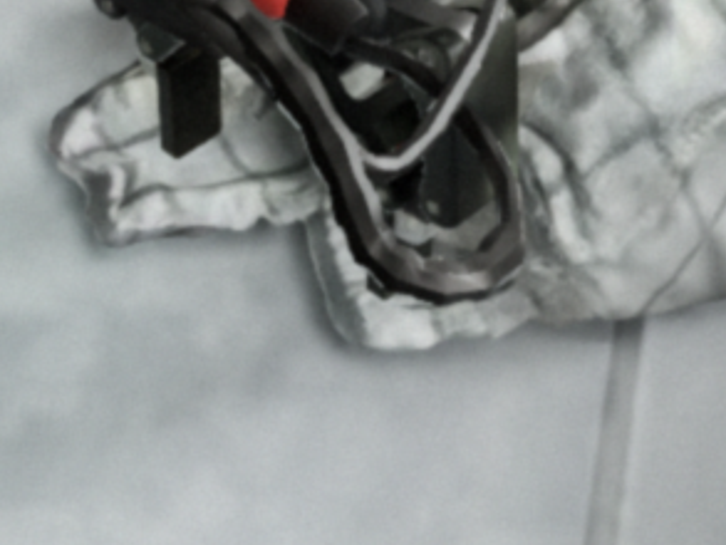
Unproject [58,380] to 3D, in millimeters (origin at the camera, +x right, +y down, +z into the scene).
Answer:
(-95, 34, 538)

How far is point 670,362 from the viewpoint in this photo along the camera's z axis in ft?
1.749

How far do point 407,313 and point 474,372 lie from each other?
0.092ft

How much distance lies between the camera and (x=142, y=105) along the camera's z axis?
24.03 inches

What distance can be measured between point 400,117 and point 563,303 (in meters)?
0.095

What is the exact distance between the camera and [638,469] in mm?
502

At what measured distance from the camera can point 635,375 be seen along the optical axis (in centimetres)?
53.0

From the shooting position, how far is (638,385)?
0.526 metres

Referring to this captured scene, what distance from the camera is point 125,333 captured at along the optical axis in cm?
55.5

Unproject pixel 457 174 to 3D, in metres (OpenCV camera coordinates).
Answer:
(0.025, -0.026, 0.453)

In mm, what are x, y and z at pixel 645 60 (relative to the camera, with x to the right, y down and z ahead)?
(81, -61, 501)

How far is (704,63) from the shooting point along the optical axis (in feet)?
1.648

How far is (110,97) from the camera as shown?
0.604 meters

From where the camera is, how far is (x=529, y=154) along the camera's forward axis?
0.516m

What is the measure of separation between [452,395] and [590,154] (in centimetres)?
8.7

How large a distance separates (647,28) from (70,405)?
0.681 feet
